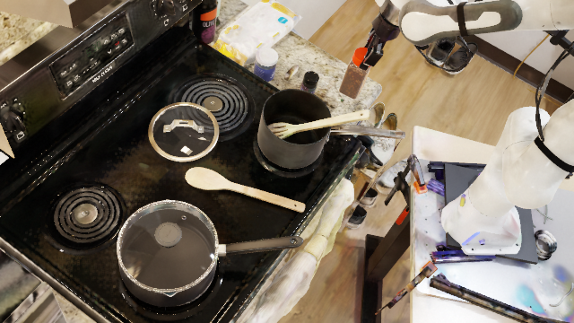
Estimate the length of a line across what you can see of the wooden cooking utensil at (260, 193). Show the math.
Actual span ≈ 30.2 cm
Endpoints: (185, 174), (304, 204)
Apparent span = √((304 - 185)² + (204 - 174)²) = 123 px
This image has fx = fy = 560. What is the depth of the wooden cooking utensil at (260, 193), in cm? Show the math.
Distance from the camera = focal length · actual span / apparent span = 560 · 30.2 / 123 = 137.5 cm
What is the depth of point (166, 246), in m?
1.093
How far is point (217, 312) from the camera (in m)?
1.200
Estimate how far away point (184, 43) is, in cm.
159.4
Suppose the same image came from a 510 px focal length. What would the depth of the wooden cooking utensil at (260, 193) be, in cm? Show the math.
Distance from the camera = focal length · actual span / apparent span = 510 · 30.2 / 123 = 125.2 cm
